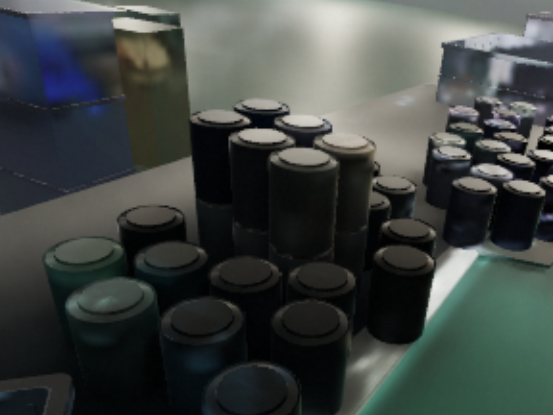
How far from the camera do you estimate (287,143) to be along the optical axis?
0.511 metres

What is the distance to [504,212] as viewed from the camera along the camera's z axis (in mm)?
658

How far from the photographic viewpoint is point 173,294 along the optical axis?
46.4cm

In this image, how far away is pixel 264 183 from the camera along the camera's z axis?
19.91 inches

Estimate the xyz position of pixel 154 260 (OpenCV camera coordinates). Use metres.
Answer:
(-0.097, 0.047, 0.473)

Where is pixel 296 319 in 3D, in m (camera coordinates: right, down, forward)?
(0.016, 0.085, 0.394)

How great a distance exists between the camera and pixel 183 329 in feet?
1.266

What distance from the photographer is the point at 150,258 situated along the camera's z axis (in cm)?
47.6

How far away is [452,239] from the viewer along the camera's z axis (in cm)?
67.1

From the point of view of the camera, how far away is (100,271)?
1.538ft

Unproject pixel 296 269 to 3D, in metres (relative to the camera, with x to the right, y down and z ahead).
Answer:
(0.020, 0.056, 0.466)

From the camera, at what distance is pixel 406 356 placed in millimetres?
493
